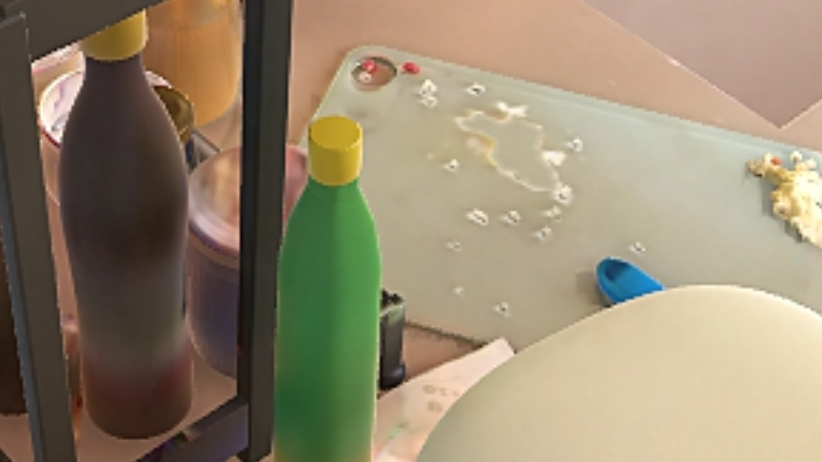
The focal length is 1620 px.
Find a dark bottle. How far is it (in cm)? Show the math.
Location: (101, 183)
Endpoints: (66, 247), (188, 243)
Size in pixels = √((188 - 66)² + (247 - 243)²) = 122 px
Physical size ≈ 5.6 cm
Depth = focal length · physical size / size in pixels = 1620 · 5.6 / 122 = 74.4 cm
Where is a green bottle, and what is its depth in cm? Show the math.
Location: (321, 423)
Endpoints: (274, 365), (379, 368)
Size in pixels = √((379 - 274)² + (368 - 365)²) = 105 px
Physical size ≈ 4.8 cm
Depth = focal length · physical size / size in pixels = 1620 · 4.8 / 105 = 74.1 cm
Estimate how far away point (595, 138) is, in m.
1.071
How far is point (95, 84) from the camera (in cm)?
69.6
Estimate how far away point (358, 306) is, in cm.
70.1
